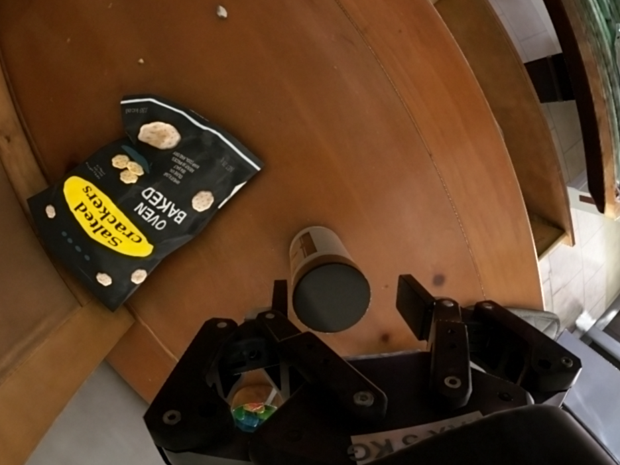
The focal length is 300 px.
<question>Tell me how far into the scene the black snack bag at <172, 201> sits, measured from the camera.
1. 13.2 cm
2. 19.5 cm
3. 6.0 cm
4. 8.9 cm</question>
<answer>2</answer>
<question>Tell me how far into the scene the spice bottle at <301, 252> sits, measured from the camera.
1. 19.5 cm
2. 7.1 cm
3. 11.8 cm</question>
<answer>1</answer>
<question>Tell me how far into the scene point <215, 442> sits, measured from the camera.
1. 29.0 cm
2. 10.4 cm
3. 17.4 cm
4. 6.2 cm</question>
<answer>4</answer>
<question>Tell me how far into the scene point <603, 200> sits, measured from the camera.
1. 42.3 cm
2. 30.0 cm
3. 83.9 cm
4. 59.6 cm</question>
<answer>1</answer>
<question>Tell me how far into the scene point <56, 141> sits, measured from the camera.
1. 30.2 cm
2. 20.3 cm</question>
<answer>2</answer>
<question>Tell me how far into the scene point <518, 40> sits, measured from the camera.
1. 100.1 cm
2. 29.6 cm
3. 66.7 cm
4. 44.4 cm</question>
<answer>1</answer>
